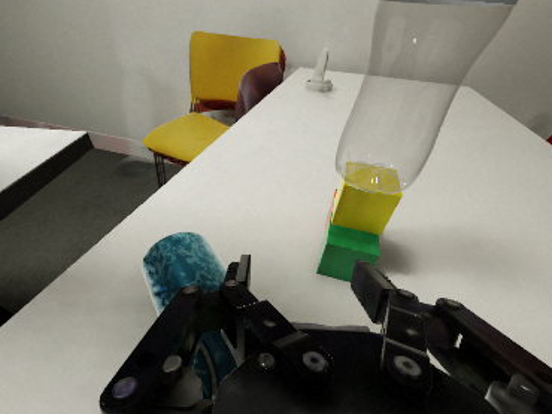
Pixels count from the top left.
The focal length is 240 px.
> Between the yellow block at <370, 219> and point <233, 33>, what's the distance (m)? Number only.
1.439
> How far away does the green block at <337, 243> sit from the point where this was shot (m)? Number only.
0.229
> what is distance of the yellow block at <370, 219> to the camera
I need it in m. Number only.
0.235
> What is the Euclidean distance between the clear bottle at <446, 36> and point <458, 134> (m)? Number only.
0.627
> Is the clear bottle at <446, 36> nearer the camera than point <458, 134> is? (Y/N)
Y.
> nearer the camera? point <233, 33> or point <485, 313>
point <485, 313>
